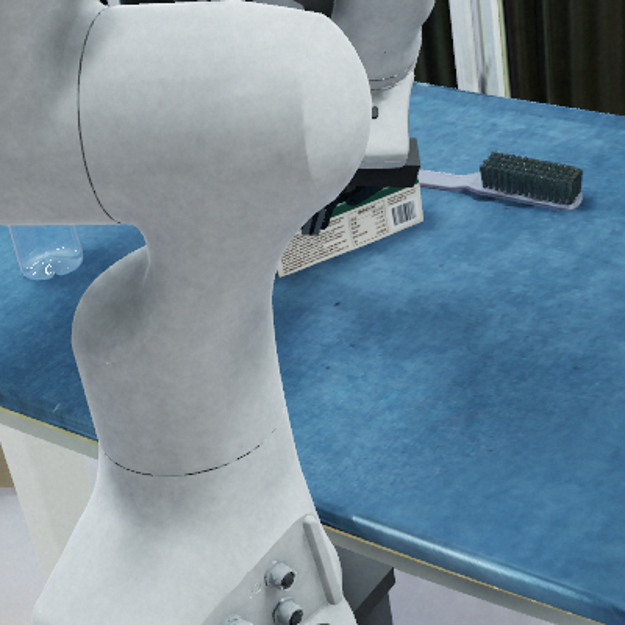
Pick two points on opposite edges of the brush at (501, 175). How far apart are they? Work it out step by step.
Actual span ~ 4.1 cm
Endpoints: (498, 198), (505, 155)
Span in the image = sqrt((505 - 498)**2 + (198 - 155)**2) = 44 px
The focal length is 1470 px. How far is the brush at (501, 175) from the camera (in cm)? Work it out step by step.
Distance from the camera = focal length * actual span / span in the image = 1470 * 4.1 / 44 = 137.0 cm
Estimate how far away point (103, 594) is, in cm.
81.9
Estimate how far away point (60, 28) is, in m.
0.699
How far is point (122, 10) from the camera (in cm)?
72.0
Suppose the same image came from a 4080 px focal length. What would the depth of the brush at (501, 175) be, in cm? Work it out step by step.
Distance from the camera = focal length * actual span / span in the image = 4080 * 4.1 / 44 = 380.2 cm
